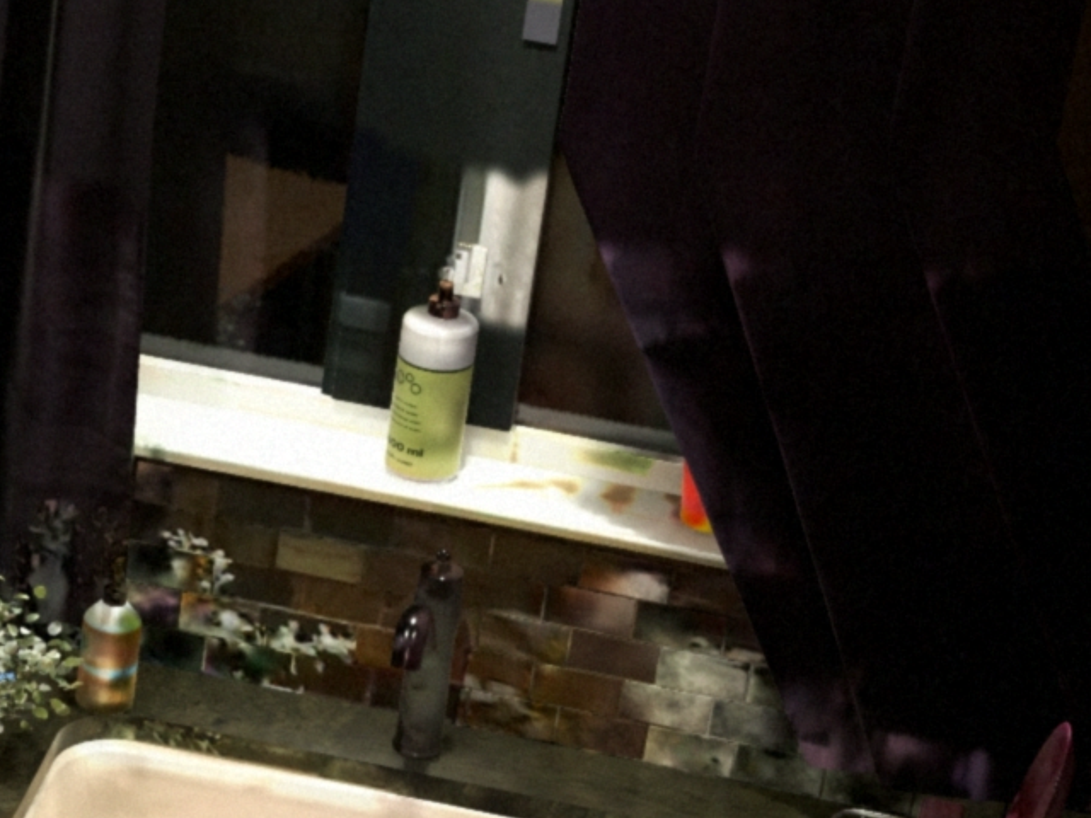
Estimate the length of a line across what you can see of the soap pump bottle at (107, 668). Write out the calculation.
Real span: about 12.2 cm
Endpoints: (103, 713), (114, 606)
Span in pixels = sqrt((114 - 103)^2 + (713 - 606)^2) = 108 px
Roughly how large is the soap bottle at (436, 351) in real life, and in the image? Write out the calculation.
Real span: about 22.5 cm
Endpoints: (418, 482), (447, 279)
Span in pixels = sqrt((447 - 418)^2 + (482 - 279)^2) = 205 px
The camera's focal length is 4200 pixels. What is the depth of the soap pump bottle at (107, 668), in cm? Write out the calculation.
Distance from the camera = focal length * real span / span in pixels = 4200 * 12.2 / 108 = 474.4 cm
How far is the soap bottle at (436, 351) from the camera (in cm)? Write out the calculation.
Distance from the camera = focal length * real span / span in pixels = 4200 * 22.5 / 205 = 461.0 cm
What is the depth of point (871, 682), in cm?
442.5
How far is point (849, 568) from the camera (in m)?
4.37
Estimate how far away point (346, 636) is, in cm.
459.8
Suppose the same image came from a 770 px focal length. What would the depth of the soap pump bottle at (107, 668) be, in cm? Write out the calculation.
Distance from the camera = focal length * real span / span in pixels = 770 * 12.2 / 108 = 87.0 cm
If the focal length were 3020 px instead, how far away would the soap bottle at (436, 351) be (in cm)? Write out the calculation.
Distance from the camera = focal length * real span / span in pixels = 3020 * 22.5 / 205 = 331.5 cm
